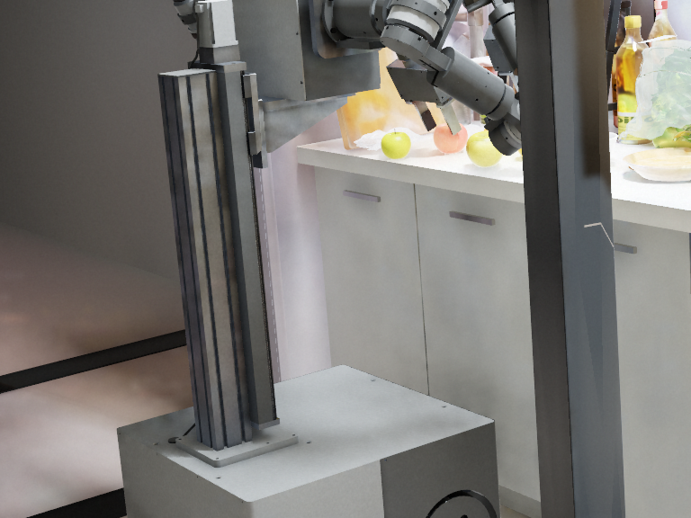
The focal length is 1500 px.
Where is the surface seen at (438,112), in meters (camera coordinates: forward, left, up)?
(3.586, -0.223, 0.350)

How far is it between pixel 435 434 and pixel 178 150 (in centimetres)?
73.9

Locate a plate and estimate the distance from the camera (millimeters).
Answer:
(678,166), 2752 millimeters

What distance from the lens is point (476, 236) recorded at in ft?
10.23

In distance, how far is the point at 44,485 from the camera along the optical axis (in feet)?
12.09

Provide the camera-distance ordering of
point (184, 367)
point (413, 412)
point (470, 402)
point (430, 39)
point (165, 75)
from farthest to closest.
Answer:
1. point (184, 367)
2. point (470, 402)
3. point (413, 412)
4. point (165, 75)
5. point (430, 39)

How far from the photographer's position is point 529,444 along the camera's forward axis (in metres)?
3.11

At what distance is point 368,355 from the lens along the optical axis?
355.5cm

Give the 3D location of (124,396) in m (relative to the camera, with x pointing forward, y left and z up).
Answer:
(4.323, 0.638, -0.396)

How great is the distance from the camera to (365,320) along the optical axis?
353.4cm

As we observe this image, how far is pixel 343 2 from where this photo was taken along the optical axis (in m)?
2.66

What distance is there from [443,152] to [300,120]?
0.54 meters

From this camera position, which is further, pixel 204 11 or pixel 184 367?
pixel 184 367

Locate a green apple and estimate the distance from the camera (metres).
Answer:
(402, 147), 3.246 metres

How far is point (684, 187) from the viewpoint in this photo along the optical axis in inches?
107.53

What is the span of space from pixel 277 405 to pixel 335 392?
0.436 ft

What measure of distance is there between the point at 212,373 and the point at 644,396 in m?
0.81

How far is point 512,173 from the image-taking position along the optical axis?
3.00 meters

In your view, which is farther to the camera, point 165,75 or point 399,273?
point 399,273
